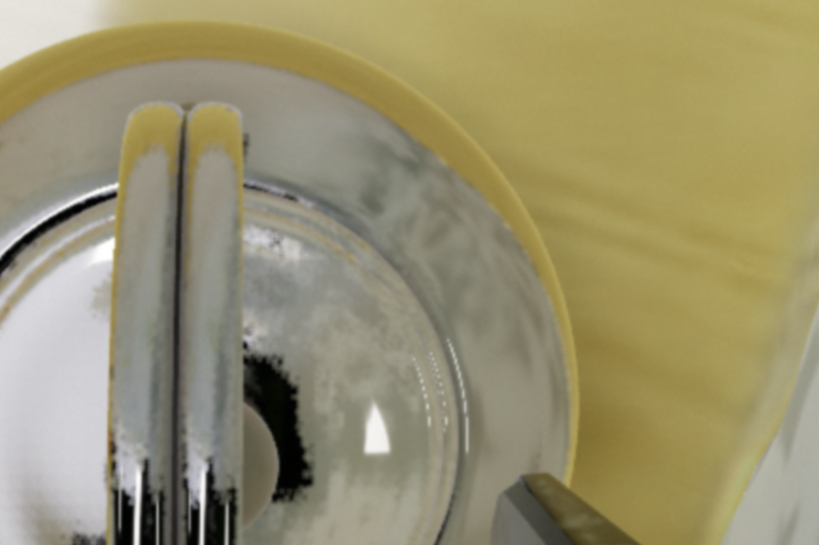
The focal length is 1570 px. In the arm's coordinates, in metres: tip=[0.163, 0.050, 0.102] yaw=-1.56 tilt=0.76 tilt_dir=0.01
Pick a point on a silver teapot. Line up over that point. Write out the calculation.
Silver teapot: pixel (168, 413)
Spot straight below the gripper: (202, 427)
Gap right in the image ≈ -0.003 m
Gap up in the image ≈ 0.001 m
Image right, in the arm's axes = (cos(yaw), sin(yaw)) = (cos(-1.56), sin(-1.56)) = (0.011, -1.000)
Image up, in the arm's axes = (-sin(yaw), cos(yaw)) = (1.000, 0.011)
Move = gap right · image right + gap up · image up = -0.003 · (0.011, -1.000) + 0.001 · (1.000, 0.011) = (0.001, 0.003) m
Goal = tip + move = (0.163, 0.050) + (0.001, 0.003) = (0.164, 0.053) m
Distance to move = √(0.001² + 0.003²) = 0.003 m
Lined up already (within 0.02 m)? 0.003 < 0.02, so yes
